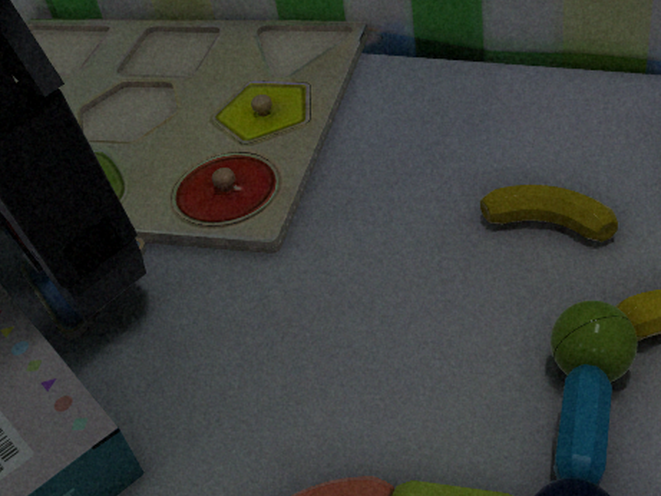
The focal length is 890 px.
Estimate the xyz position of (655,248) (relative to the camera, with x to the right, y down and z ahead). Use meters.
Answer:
(0.159, 0.000, 0.432)

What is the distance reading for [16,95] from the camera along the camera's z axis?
325 mm

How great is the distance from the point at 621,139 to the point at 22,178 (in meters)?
0.321

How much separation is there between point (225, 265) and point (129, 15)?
0.989ft

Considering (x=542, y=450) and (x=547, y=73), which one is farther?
(x=547, y=73)

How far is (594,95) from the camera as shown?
0.527 m

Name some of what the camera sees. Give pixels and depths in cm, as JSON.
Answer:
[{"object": "wooden shape puzzle board", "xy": [187, 75], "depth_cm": 61.1}, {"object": "yellow curved stick", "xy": [601, 227], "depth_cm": 43.0}, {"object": "blue strut", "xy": [584, 380], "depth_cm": 35.0}]

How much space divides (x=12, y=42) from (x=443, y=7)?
1.083 feet

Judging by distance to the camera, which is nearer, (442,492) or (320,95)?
(442,492)

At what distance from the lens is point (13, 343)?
40.8cm

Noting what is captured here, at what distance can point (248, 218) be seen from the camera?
1.596 ft

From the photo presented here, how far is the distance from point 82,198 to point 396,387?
0.523ft

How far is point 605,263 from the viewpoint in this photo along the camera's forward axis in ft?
1.415

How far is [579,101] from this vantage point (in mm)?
525

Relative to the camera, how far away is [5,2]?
30.8 centimetres

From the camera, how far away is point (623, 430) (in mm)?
365

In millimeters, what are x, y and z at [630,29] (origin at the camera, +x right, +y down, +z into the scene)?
(179, -131, 524)

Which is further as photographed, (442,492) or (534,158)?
(534,158)
